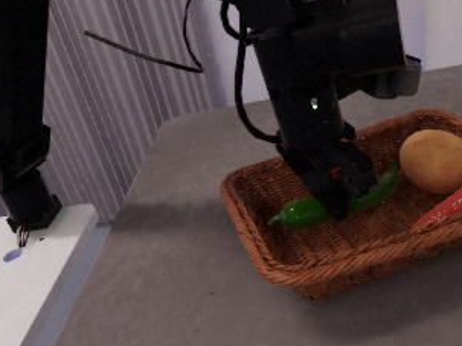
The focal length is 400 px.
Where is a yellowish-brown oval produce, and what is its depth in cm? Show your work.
Position in the image: (441, 154)
Edge pixels: (413, 184), (460, 137)
Span in pixels = √((460 - 413)² + (184 - 137)²) = 66 px
Physical span ≈ 6.8 cm
Distance = focal length × physical span / span in pixels = 400 × 6.8 / 66 = 41.2 cm
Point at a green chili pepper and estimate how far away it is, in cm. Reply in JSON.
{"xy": [298, 212], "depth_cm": 39.8}
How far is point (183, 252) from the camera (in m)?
0.467
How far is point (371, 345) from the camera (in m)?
0.319
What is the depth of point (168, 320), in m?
0.384
